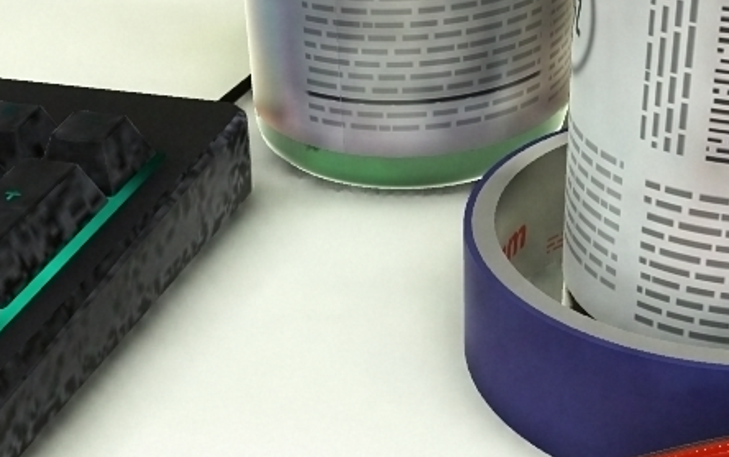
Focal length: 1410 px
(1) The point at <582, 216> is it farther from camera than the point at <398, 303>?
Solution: no
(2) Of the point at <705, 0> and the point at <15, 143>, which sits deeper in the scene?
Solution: point at <15, 143>
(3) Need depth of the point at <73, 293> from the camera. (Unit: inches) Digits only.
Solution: 9.3
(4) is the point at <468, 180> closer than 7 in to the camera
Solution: no
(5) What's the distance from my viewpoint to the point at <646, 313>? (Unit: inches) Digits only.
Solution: 8.6
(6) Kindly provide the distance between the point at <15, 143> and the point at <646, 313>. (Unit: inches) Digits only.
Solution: 4.9
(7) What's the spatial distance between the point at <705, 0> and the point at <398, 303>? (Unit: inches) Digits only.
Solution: 3.7
